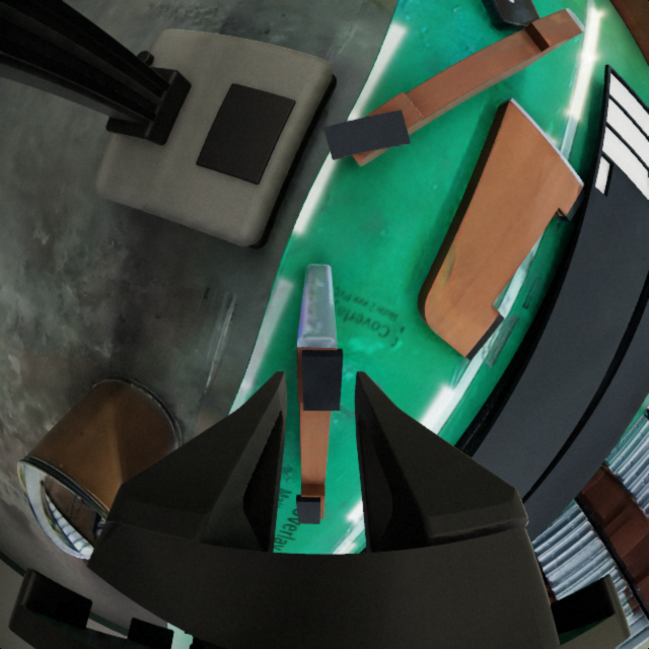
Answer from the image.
So how far away from us is pixel (479, 347) in this picture? Measure in cm.
18.7cm
So how far away from us is the brown block at (504, 61) in this picture? Measure in cm.
9.7cm
So how far away from us is pixel (247, 230) in this picture? Measure in cm.
62.5cm
